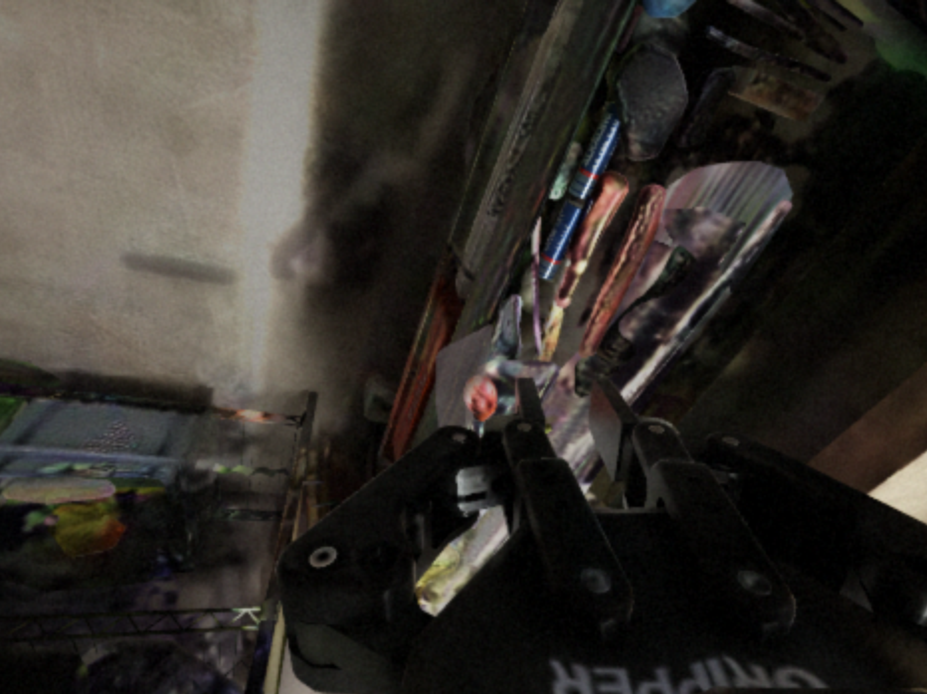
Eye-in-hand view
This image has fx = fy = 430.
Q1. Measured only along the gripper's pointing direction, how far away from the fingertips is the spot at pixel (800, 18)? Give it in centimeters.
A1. 8.0 cm

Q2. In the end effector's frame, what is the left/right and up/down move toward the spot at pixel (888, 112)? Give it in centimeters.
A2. Right: 22.8 cm, up: 12.7 cm

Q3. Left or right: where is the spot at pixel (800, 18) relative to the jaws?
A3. Right

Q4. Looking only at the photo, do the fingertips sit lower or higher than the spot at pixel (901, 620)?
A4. Higher

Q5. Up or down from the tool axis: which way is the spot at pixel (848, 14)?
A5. Up

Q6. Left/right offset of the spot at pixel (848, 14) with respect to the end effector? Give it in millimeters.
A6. Right: 141 mm

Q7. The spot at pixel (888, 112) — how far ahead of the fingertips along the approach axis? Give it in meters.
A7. 0.157 m

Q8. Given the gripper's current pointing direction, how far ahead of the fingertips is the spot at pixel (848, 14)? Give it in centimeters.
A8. 8.9 cm

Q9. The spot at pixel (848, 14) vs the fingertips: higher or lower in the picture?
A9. Higher

